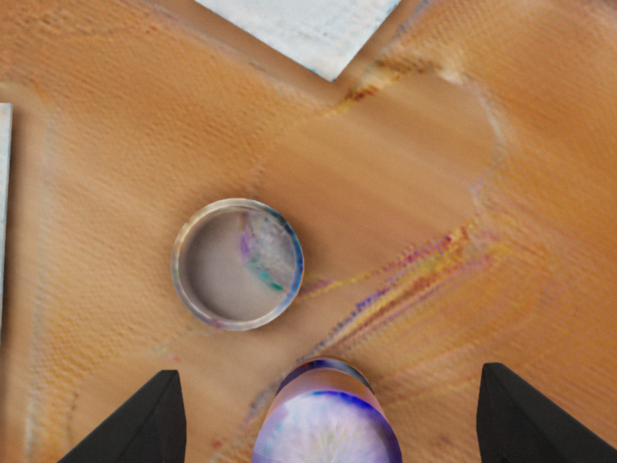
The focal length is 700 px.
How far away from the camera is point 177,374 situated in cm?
11.2

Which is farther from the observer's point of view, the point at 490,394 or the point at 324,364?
the point at 324,364

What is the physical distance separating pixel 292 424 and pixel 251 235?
62 mm

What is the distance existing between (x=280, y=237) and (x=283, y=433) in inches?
2.42

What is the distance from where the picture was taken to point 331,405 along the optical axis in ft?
0.319

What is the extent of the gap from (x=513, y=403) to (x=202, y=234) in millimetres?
80

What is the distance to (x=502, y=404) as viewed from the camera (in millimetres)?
101

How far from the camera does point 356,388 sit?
0.109m

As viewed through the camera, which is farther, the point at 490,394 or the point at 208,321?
the point at 208,321

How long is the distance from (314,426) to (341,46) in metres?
0.090

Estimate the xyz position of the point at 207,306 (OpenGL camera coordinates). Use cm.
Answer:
(-2.2, -1.6, -15.1)

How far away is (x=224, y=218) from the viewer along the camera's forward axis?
15.3 centimetres

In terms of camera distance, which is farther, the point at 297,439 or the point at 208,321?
the point at 208,321

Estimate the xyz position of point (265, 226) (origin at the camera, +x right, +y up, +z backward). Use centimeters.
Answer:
(-0.9, 0.1, -15.2)

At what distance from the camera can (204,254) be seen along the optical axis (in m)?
0.152

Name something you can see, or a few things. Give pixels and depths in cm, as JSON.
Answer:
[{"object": "small round cap", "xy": [224, 256], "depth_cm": 15.2}]

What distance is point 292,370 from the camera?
14.5 centimetres

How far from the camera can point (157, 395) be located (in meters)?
0.101
